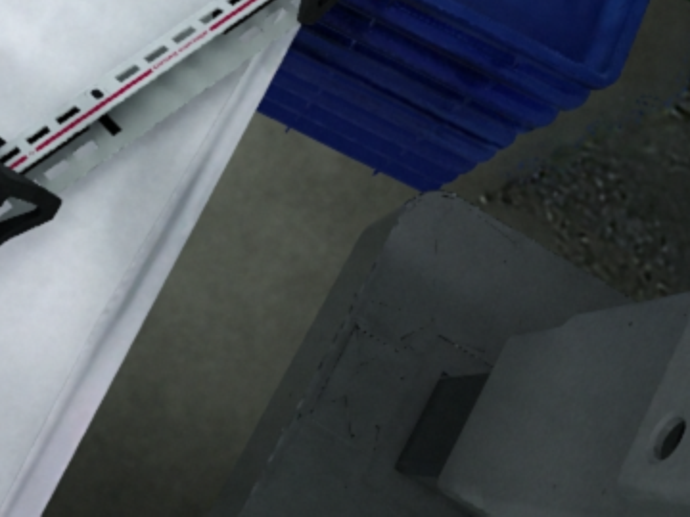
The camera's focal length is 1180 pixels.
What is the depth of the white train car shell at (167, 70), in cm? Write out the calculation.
Actual size ~ 4.4 cm
Endpoints: (150, 44), (189, 101)
Size in pixels = sqrt((189 - 150)**2 + (101 - 44)**2) = 69 px
Distance = focal length * actual size / size in pixels = 1180 * 4.4 / 69 = 75.2 cm
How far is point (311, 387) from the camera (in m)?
1.299
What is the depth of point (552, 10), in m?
1.139
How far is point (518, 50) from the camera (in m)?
1.068
